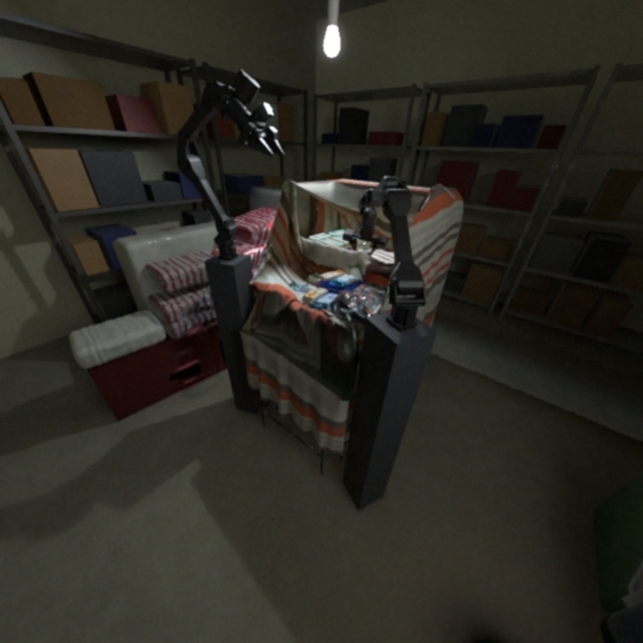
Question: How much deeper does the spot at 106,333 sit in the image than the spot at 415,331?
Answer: 0.65 m

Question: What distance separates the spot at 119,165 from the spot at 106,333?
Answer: 1.23 m

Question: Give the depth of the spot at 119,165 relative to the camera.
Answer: 1.81 m

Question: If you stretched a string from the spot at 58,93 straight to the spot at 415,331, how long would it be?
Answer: 2.32 m

